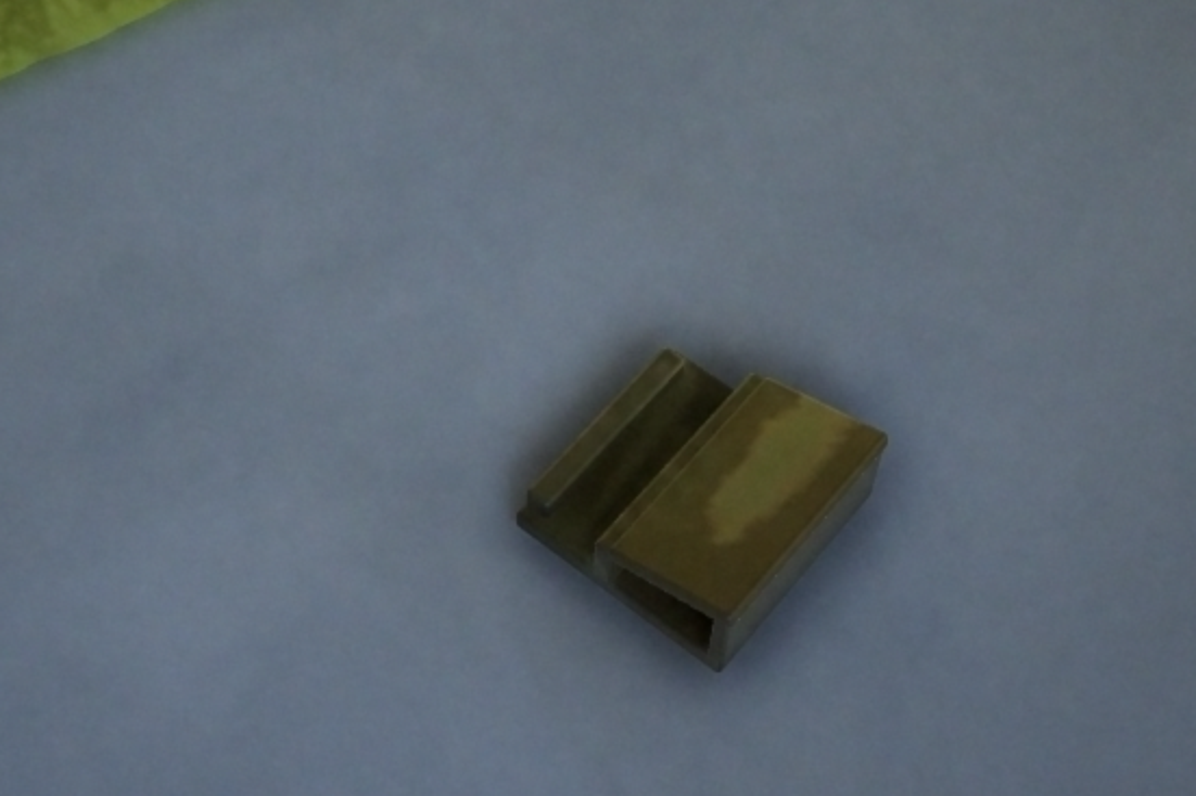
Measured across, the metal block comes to 42 millimetres.
